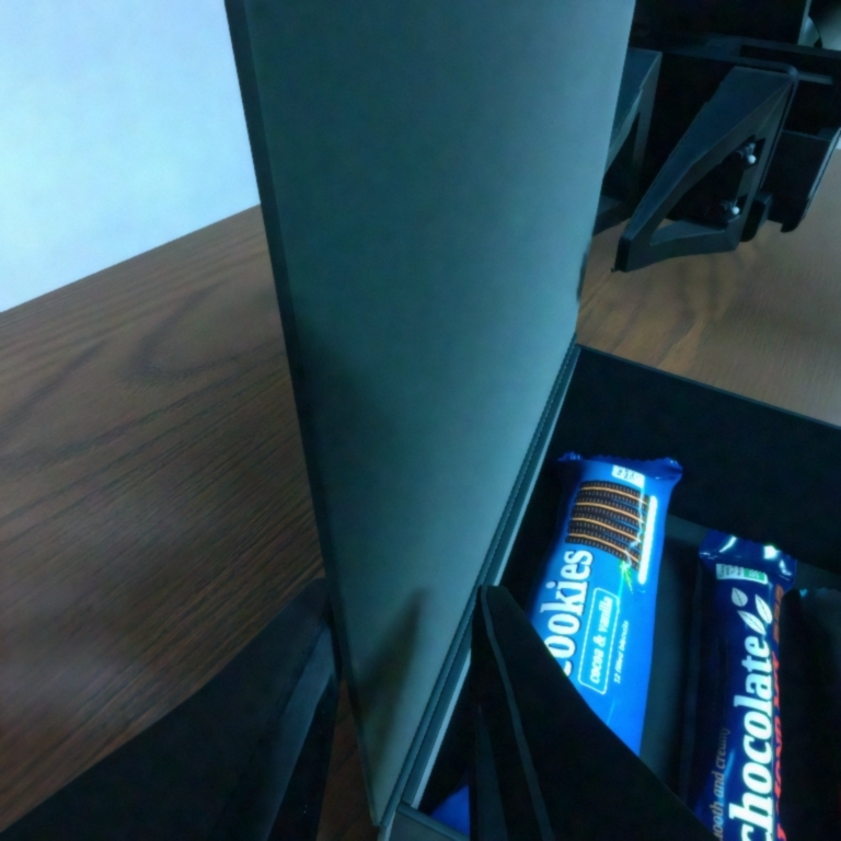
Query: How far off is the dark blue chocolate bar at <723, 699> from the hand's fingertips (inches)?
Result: Distance is 6.9 in.
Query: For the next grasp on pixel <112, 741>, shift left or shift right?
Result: Left, no doubt.
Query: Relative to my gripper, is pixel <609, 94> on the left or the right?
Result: right
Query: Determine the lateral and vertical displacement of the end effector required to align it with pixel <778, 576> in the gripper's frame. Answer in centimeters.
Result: It's 14.5 cm right and 10.5 cm down in the gripper's frame.
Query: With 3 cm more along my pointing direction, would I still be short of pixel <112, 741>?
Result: Yes
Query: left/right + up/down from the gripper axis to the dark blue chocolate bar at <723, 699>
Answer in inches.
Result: Shift 4.2 in right and 4.6 in down.
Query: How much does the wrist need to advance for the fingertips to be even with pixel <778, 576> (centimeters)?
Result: I'd say 12.8 cm.
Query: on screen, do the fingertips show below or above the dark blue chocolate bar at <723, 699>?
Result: In the picture, the fingertips are above the dark blue chocolate bar at <723, 699>.
